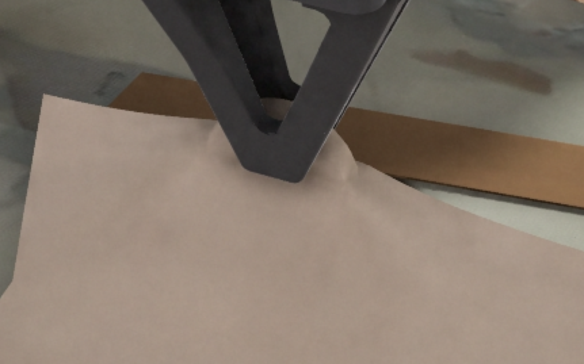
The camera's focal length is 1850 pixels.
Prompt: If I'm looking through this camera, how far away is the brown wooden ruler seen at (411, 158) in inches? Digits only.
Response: 19.3

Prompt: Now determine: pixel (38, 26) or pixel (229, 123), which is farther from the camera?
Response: pixel (38, 26)

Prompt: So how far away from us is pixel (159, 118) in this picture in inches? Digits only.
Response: 17.3

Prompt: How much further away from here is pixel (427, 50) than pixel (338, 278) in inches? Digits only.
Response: 4.4

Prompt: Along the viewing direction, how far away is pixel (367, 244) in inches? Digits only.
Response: 16.4

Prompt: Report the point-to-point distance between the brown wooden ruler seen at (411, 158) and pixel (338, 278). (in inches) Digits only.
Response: 3.2

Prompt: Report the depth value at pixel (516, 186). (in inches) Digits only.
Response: 19.0

